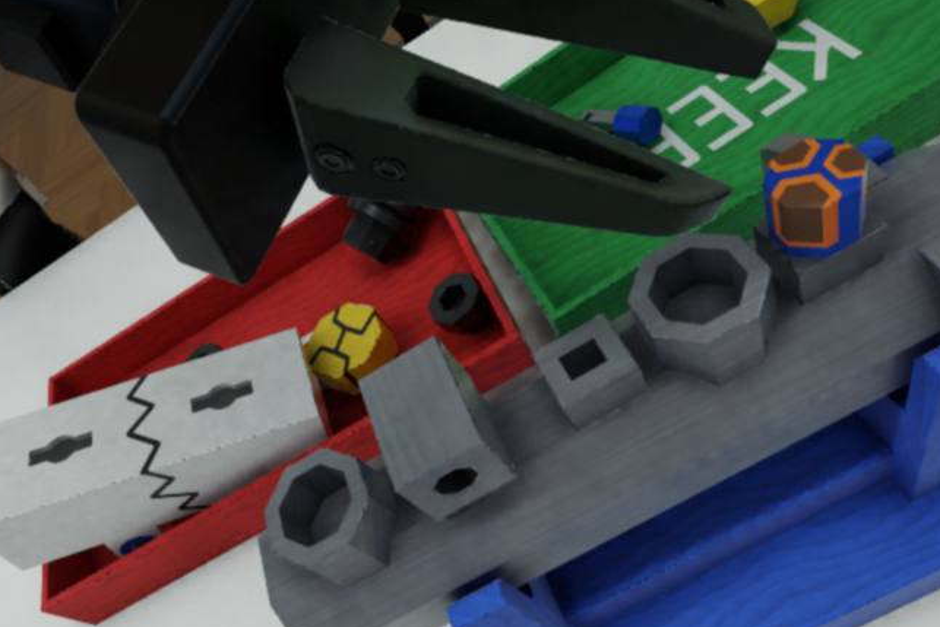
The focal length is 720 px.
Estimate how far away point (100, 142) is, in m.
0.108
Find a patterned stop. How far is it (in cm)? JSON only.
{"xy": [832, 200], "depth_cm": 12.7}
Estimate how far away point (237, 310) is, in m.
0.414
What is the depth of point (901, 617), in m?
0.216
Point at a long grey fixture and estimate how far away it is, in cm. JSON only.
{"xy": [921, 279], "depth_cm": 14.6}
